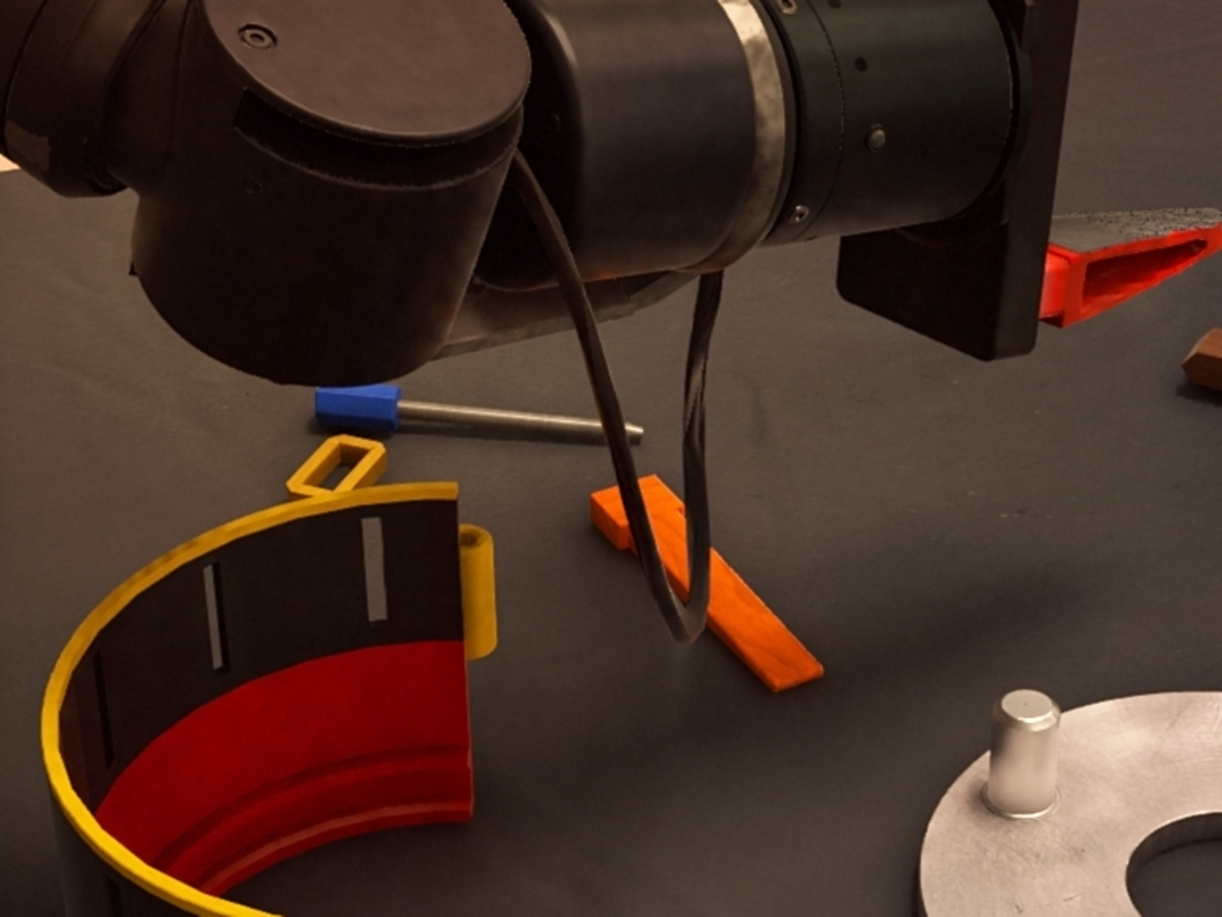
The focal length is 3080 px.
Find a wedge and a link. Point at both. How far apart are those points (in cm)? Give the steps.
Wedge: pixel (762, 629), depth ≈ 73.7 cm
Link: pixel (368, 452), depth ≈ 80.6 cm
Difference in the image plane ≈ 10.9 cm
Depth difference = 80.6 − 73.7 = 6.9 cm
Straight-line distance = √(difference in the image plane² + depth difference²) = √(10.9² + 6.9²) = 12.9 cm
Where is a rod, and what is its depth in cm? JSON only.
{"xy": [373, 405], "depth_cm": 81.9}
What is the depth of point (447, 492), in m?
0.643
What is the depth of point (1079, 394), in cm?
83.7
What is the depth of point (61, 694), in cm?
58.5
